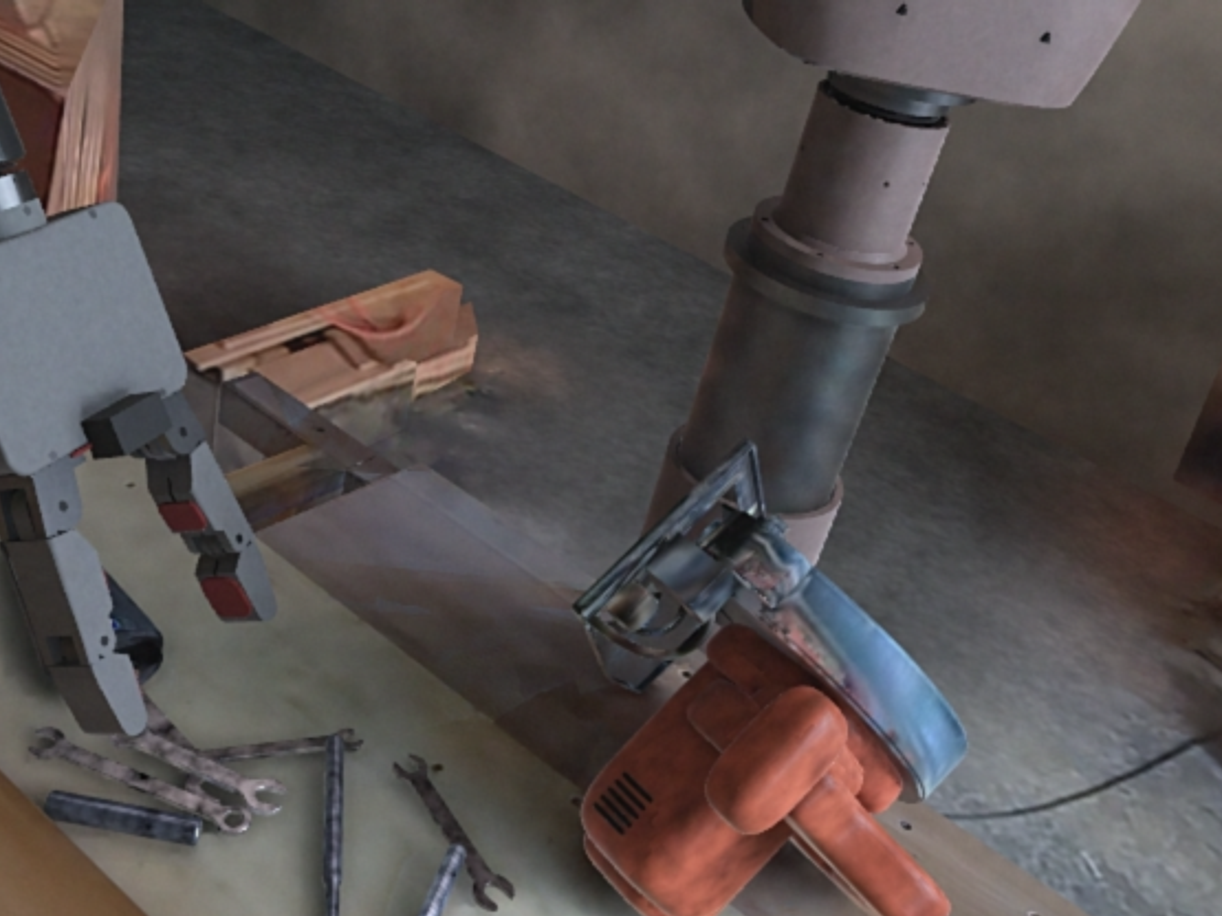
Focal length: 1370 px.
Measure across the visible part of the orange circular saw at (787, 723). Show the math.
Actual size ≈ 22.1 cm
Edge pixels: (596, 869), (896, 642)
Size in the image = √((896 - 596)² + (869 - 642)²) = 376 px
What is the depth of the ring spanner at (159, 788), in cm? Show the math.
Actual size ≈ 13.5 cm
Edge pixels: (53, 746), (249, 825)
Size in the image = √((249 - 53)² + (825 - 746)²) = 211 px
Depth = focal length · actual size / size in the image = 1370 · 13.5 / 211 = 87.7 cm
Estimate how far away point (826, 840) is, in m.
0.734
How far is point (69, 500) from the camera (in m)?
0.730
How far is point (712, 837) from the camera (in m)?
0.758
